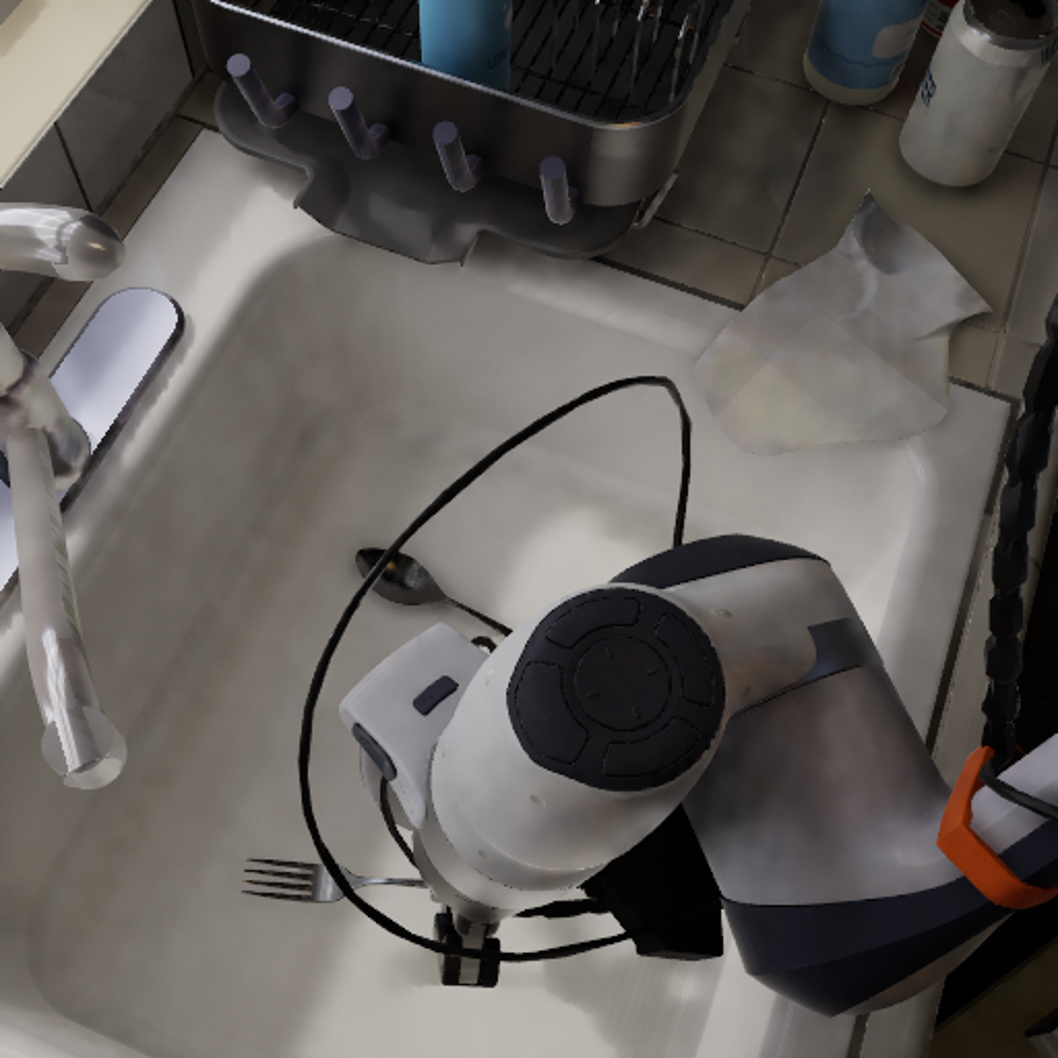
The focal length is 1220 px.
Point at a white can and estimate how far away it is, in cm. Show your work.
Position in the image: (1011, 52)
Endpoints: (930, 64), (1026, 105)
Size in the image = √((1026 − 930)² + (105 − 64)²) = 104 px
Actual size ≈ 6.4 cm
Depth = focal length × actual size / size in the image = 1220 × 6.4 / 104 = 75.1 cm
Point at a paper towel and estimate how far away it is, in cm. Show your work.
Position in the image: (773, 393)
Endpoints: (775, 282), (917, 433)
Size in the image = √((917 − 775)² + (433 − 282)²) = 207 px
Actual size ≈ 12.8 cm
Depth = focal length × actual size / size in the image = 1220 × 12.8 / 207 = 75.4 cm
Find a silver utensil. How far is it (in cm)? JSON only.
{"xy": [408, 592], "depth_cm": 87.0}
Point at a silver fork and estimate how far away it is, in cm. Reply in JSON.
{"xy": [327, 893], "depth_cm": 70.7}
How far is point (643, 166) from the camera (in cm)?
69.7
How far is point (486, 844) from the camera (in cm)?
47.1
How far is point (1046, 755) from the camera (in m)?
0.38
